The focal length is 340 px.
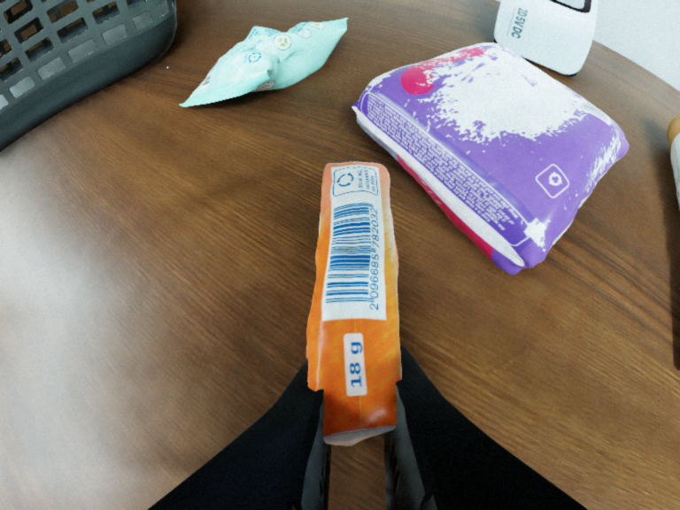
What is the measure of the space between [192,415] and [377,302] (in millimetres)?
91

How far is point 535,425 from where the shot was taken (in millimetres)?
106

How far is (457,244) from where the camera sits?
15.0 centimetres

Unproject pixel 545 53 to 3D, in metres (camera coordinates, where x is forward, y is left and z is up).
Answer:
(0.232, -0.184, 0.180)

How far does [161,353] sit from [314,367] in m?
0.091

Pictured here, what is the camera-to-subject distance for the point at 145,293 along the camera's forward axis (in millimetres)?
143

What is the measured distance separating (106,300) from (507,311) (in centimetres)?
18.5

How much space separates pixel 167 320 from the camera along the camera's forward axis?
0.135m

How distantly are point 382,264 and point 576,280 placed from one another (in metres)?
0.117

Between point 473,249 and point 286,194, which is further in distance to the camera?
point 286,194

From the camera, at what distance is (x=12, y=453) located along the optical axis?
0.096 m

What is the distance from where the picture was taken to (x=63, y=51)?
0.637 feet

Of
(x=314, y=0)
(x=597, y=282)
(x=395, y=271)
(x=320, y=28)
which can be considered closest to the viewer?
(x=395, y=271)

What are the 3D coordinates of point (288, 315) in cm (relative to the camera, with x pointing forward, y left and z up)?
(13.6, 2.1, -2.4)

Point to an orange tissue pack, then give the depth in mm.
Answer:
[357, 263], 79 mm

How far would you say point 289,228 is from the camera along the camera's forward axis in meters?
0.158

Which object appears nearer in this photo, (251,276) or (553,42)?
(251,276)

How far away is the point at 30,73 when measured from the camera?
0.188m
